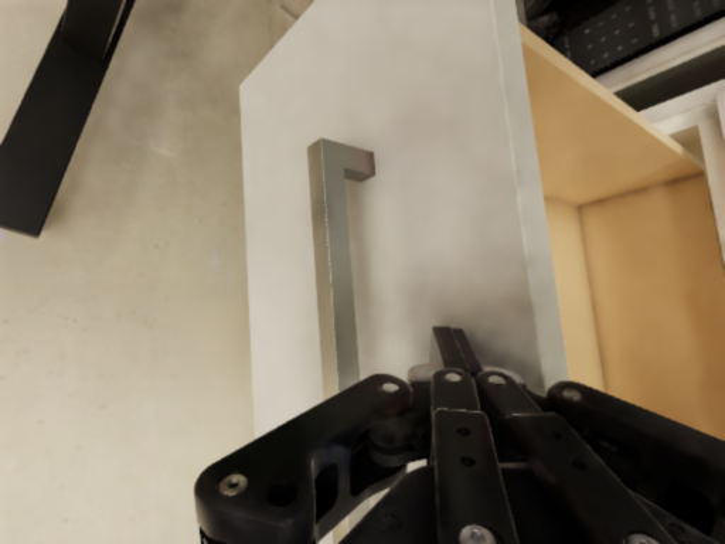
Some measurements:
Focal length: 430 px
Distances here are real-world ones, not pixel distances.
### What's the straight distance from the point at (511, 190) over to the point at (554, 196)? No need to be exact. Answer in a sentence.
The point at (511, 190) and the point at (554, 196) sit about 45 centimeters from each other.

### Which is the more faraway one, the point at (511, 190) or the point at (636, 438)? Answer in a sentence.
Of the point at (511, 190) and the point at (636, 438), the one sitting further away is the point at (511, 190).

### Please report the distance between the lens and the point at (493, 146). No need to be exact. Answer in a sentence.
From the viewpoint of this photo, the point at (493, 146) is 16 centimeters away.

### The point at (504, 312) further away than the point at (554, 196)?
Nope

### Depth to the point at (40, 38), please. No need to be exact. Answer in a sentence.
From where the picture was taken, the point at (40, 38) is about 64 centimeters away.

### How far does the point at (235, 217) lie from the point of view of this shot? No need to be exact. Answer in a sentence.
In camera coordinates, the point at (235, 217) has a depth of 79 centimeters.

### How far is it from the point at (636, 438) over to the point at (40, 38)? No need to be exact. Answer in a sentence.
Measured point to point, the point at (636, 438) and the point at (40, 38) are 86 centimeters apart.

